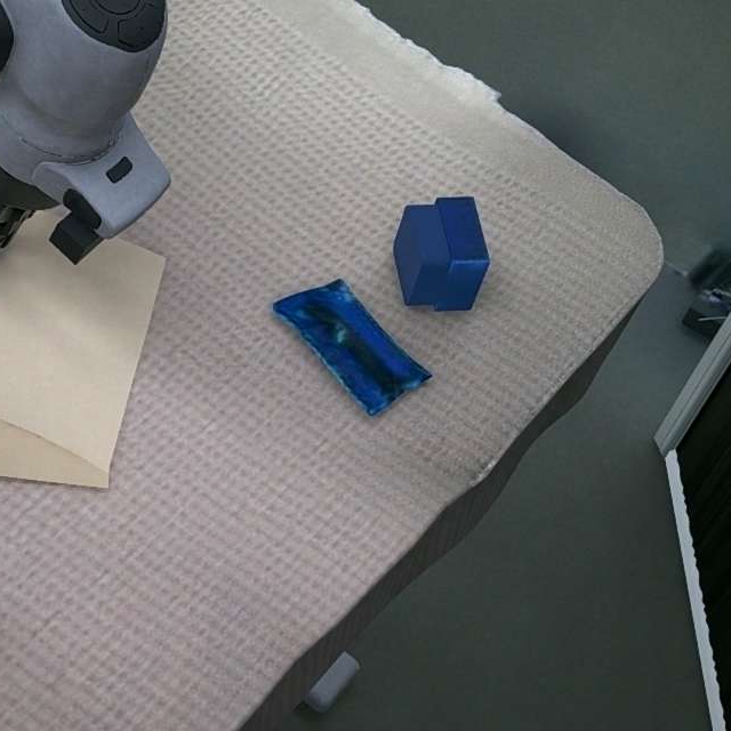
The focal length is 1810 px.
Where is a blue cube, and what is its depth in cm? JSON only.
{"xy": [430, 234], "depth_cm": 138.3}
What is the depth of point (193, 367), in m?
1.35
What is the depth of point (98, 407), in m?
1.31
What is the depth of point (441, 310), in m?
1.42
